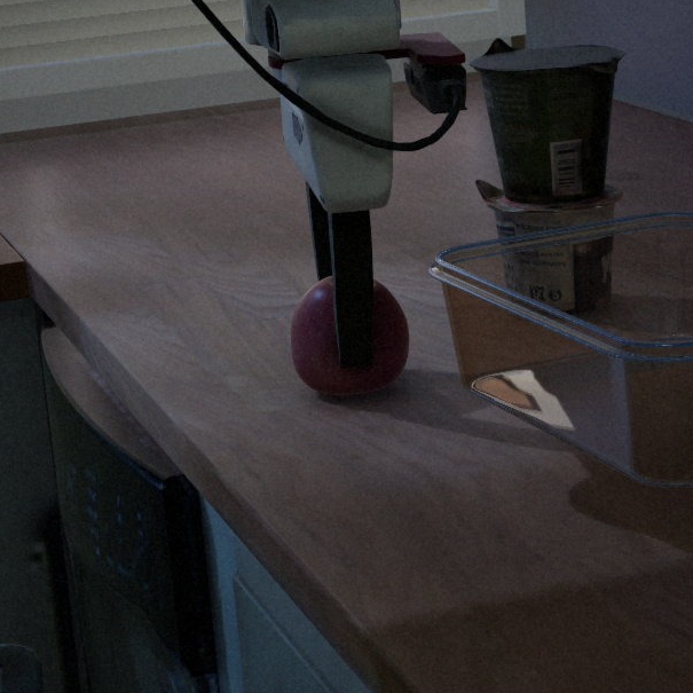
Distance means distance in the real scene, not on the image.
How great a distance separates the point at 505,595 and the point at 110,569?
20.78 inches

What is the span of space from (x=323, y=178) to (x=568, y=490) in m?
0.212

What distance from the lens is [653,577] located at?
39.17 inches

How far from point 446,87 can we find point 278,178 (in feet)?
2.528

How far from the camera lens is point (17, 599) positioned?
1.823m

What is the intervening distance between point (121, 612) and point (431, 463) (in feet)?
1.579

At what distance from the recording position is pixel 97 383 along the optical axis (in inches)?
60.89

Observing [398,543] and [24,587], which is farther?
[24,587]

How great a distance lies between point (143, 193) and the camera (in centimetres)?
196.8

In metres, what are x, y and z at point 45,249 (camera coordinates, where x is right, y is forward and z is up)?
(-0.235, 1.775, 0.076)

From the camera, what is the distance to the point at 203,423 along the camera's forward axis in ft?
4.201

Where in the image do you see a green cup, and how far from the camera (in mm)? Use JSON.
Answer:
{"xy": [561, 140], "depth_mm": 1417}

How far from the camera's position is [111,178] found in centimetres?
205.1

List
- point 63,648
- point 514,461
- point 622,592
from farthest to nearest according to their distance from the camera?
1. point 63,648
2. point 514,461
3. point 622,592

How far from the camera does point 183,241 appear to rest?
176.1cm

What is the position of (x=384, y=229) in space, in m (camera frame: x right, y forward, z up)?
(0.029, 1.741, 0.089)

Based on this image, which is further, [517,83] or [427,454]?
[517,83]

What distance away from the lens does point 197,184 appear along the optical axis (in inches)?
78.10
